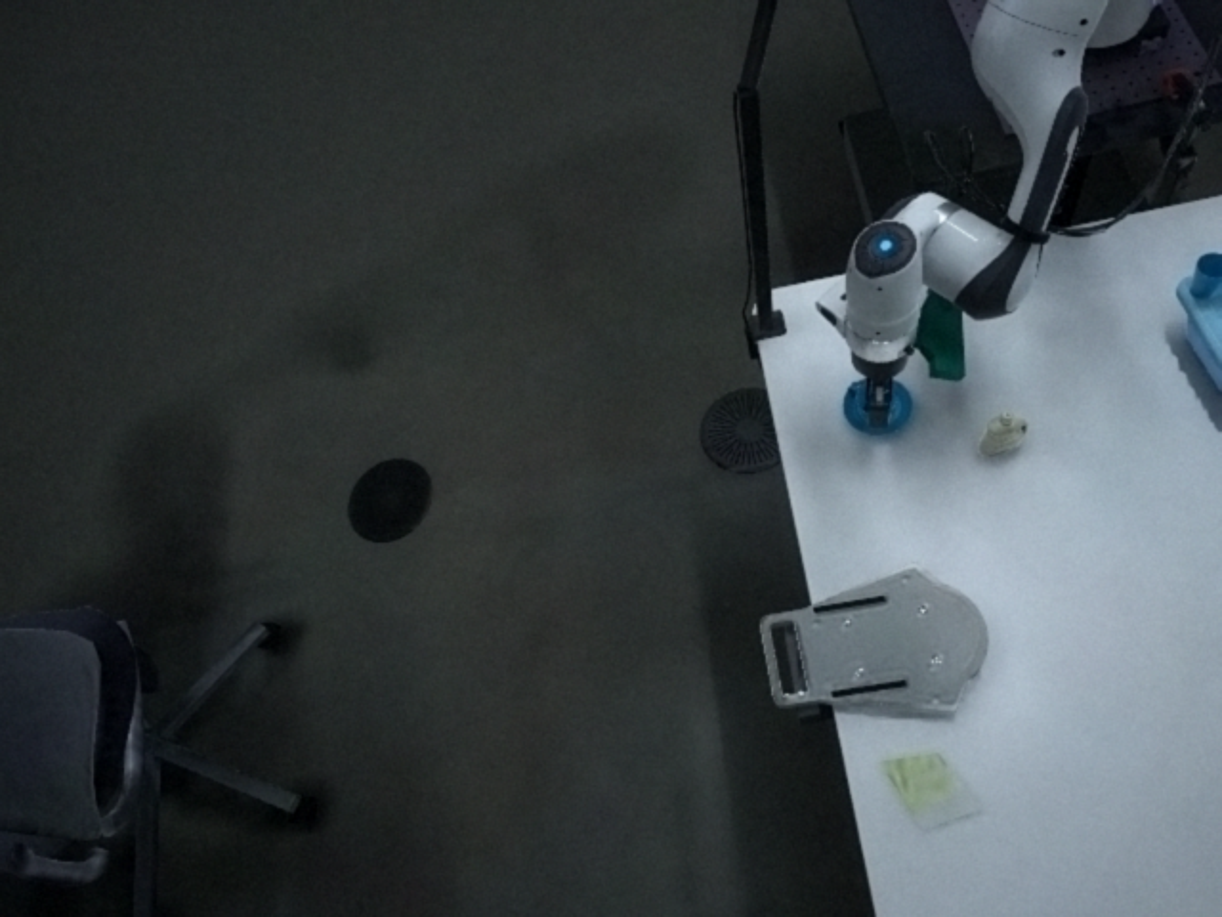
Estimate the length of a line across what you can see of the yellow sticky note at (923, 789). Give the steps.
Physical size: about 6.8 cm
Edge pixels: (905, 801), (952, 772)
Size in pixels = sqrt((952 - 905)^2 + (801 - 772)^2) = 55 px
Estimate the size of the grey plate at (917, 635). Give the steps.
Physical size: about 28.1 cm
Edge pixels: (767, 668), (987, 628)
Size in pixels = sqrt((987 - 767)^2 + (668 - 628)^2) = 224 px
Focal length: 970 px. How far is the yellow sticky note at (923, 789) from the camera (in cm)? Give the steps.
Depth = focal length * physical size / size in pixels = 970 * 6.8 / 55 = 119.9 cm
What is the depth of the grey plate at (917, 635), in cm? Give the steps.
Depth = focal length * physical size / size in pixels = 970 * 28.1 / 224 = 121.7 cm
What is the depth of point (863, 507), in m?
1.358
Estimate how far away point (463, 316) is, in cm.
251.9
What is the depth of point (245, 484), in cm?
242.8
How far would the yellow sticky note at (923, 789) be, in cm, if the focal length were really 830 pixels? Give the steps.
Depth = focal length * physical size / size in pixels = 830 * 6.8 / 55 = 102.6 cm
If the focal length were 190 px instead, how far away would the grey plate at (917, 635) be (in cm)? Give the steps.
Depth = focal length * physical size / size in pixels = 190 * 28.1 / 224 = 23.8 cm
